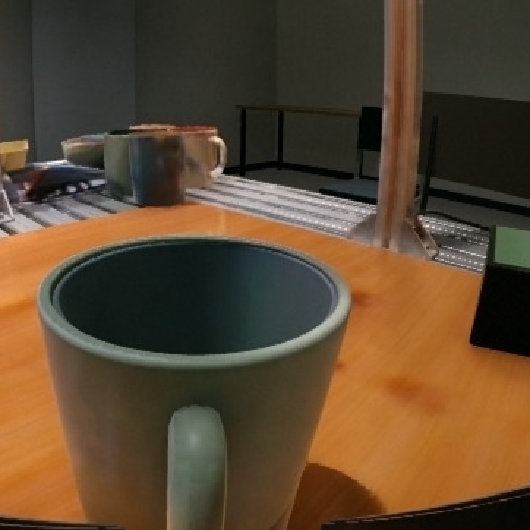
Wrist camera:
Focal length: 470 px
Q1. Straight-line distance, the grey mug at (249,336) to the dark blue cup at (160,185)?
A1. 17.4 inches

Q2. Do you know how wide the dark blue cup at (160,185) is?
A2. 2.8 inches

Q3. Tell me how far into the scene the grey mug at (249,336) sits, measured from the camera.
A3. 6.3 inches

